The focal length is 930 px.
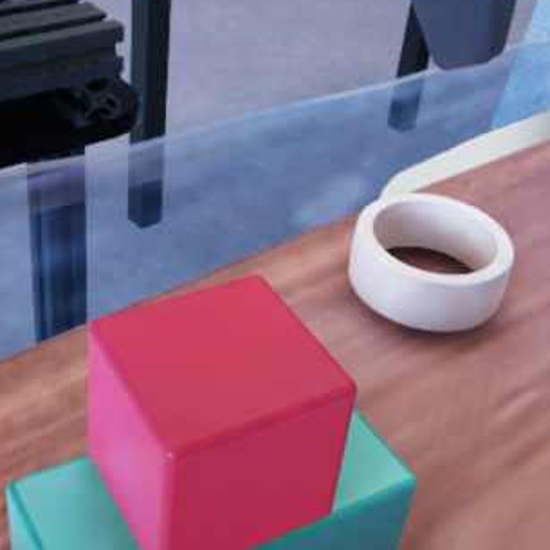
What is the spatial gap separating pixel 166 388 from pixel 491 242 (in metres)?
0.143

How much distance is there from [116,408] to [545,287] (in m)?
0.159

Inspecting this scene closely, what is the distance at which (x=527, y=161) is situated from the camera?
0.315 meters

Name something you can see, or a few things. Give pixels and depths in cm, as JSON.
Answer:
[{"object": "ring", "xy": [431, 219], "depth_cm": 26.0}, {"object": "red cube", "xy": [217, 440], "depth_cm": 12.2}]

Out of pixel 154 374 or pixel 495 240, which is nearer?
pixel 154 374

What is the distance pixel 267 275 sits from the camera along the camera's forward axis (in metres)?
0.249

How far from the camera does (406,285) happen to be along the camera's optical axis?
230mm

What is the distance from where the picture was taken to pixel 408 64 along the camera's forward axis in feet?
5.676

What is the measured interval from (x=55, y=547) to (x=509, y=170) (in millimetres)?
216

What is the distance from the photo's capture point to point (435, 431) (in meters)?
0.210

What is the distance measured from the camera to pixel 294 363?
0.134 meters

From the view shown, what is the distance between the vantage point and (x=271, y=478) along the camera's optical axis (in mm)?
134

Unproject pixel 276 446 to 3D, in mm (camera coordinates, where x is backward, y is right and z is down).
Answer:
(-130, 0, 24)

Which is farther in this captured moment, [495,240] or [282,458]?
[495,240]

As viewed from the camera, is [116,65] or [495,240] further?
[116,65]

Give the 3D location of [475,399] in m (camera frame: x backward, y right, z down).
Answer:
(-0.220, 0.047, 0.029)

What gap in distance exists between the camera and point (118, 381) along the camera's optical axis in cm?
13.0
